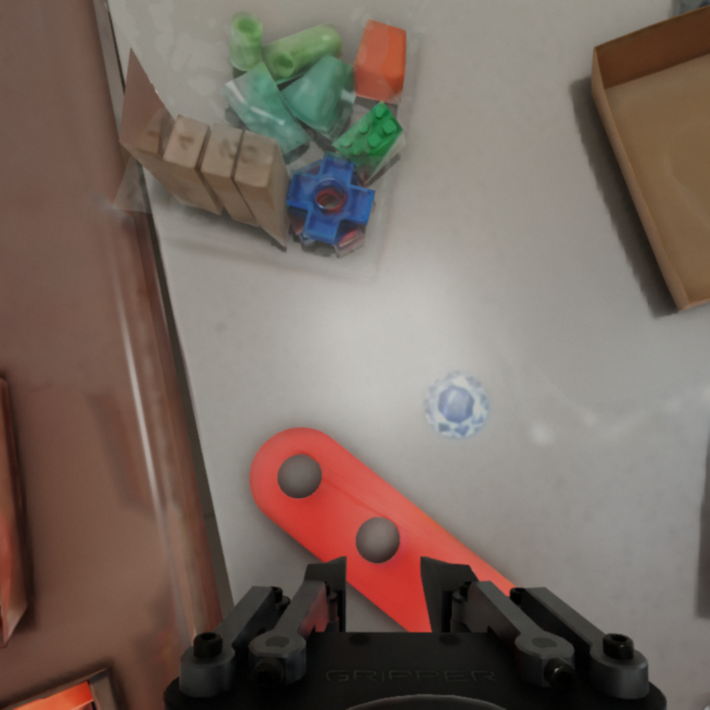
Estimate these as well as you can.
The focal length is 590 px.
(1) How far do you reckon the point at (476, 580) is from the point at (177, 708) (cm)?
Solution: 9.9cm
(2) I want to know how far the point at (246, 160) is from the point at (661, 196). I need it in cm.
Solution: 22.1cm
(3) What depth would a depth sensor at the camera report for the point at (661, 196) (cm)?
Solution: 31.8cm
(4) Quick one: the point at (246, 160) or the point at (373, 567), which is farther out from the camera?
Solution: The point at (373, 567)
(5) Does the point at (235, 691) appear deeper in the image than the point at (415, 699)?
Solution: Yes
